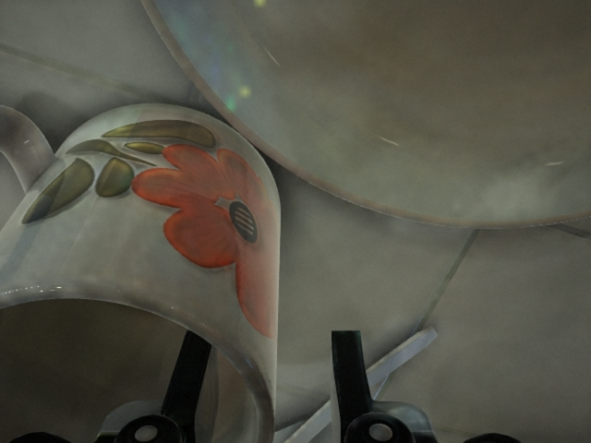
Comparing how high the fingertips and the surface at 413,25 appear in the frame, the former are lower.
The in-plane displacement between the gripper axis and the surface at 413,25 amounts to 1.6 inches to the right and 3.2 inches up.
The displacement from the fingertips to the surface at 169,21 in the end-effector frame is 1.1 inches to the left, 3.2 inches up and 1.3 inches forward.
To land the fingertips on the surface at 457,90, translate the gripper 2.2 inches to the right, 2.4 inches up and 2.5 inches forward.
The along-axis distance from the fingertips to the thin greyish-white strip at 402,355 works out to 3.4 inches.
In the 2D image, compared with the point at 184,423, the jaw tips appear higher.
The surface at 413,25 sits 7.9 inches from the camera.
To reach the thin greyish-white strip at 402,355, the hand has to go right.
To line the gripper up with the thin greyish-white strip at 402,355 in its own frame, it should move 1.9 inches to the right and 1.9 inches down.
